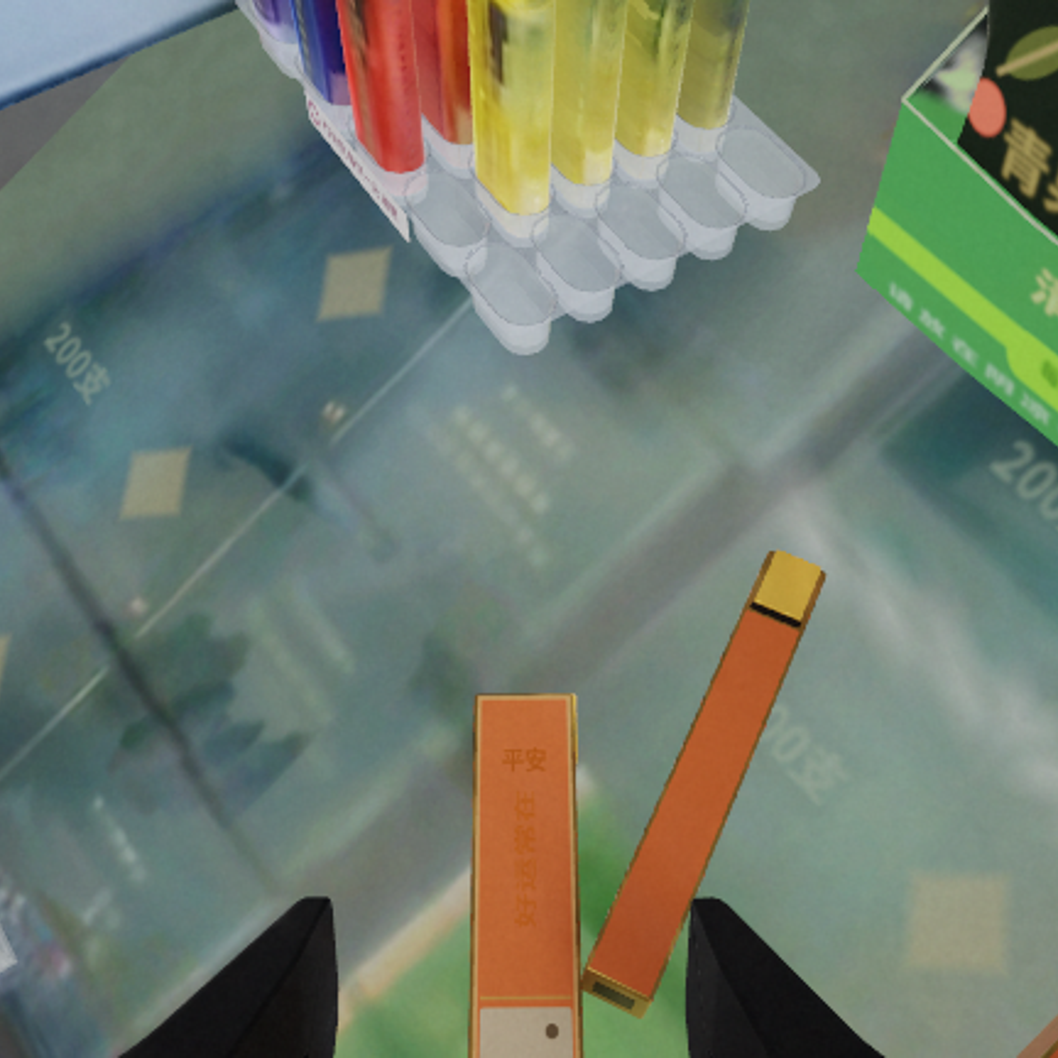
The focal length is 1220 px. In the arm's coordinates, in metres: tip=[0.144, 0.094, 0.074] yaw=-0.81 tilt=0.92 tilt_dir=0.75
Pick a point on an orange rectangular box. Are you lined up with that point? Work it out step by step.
Orange rectangular box: at (537, 789)
Going straight down, the gripper lands at: (514, 1046)
Offset right in the image ≈ 0.003 m
Offset up in the image ≈ 0.040 m
Image right, in the arm's axes = (cos(yaw), sin(yaw)) = (cos(-0.81), sin(-0.81)) = (0.689, -0.724)
Image up, in the arm's axes = (-sin(yaw), cos(yaw)) = (0.724, 0.689)
Move = offset right · image right + offset up · image up = 0.003 · (0.689, -0.724) + 0.040 · (0.724, 0.689) = (0.031, 0.025) m
Goal = tip + move = (0.144, 0.094) + (0.031, 0.025) = (0.175, 0.119) m
Length of the move = √(0.031² + 0.025²) = 0.040 m
Lined up (within 0.02 m)? 0.040 ≥ 0.02, so no
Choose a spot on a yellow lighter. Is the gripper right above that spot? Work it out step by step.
Yellow lighter: at (495, 52)
Going straight down, the gripper lands at: (514, 1046)
Offset right in the image ≈ -0.005 m
Offset up in the image ≈ 0.176 m
Image right, in the arm's axes = (cos(yaw), sin(yaw)) = (cos(-0.81), sin(-0.81)) = (0.689, -0.724)
Image up, in the arm's axes = (-sin(yaw), cos(yaw)) = (0.724, 0.689)
Move = offset right · image right + offset up · image up = -0.005 · (0.689, -0.724) + 0.176 · (0.724, 0.689) = (0.124, 0.125) m
Goal = tip + move = (0.144, 0.094) + (0.124, 0.125) = (0.268, 0.219) m
Length of the move = √(0.124² + 0.125²) = 0.176 m
Lined up (within 0.02 m)? 0.176 ≥ 0.02, so no
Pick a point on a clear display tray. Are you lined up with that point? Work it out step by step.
Clear display tray: at (601, 253)
Going straight down, the gripper lands at: (514, 1046)
Offset right in the image ≈ 0.018 m
Offset up in the image ≈ 0.161 m
Image right, in the arm's axes = (cos(yaw), sin(yaw)) = (cos(-0.81), sin(-0.81)) = (0.689, -0.724)
Image up, in the arm's axes = (-sin(yaw), cos(yaw)) = (0.724, 0.689)
Move = offset right · image right + offset up · image up = 0.018 · (0.689, -0.724) + 0.161 · (0.724, 0.689) = (0.129, 0.098) m
Goal = tip + move = (0.144, 0.094) + (0.129, 0.098) = (0.273, 0.192) m
Length of the move = √(0.129² + 0.098²) = 0.162 m
Lined up (within 0.02 m)? 0.162 ≥ 0.02, so no
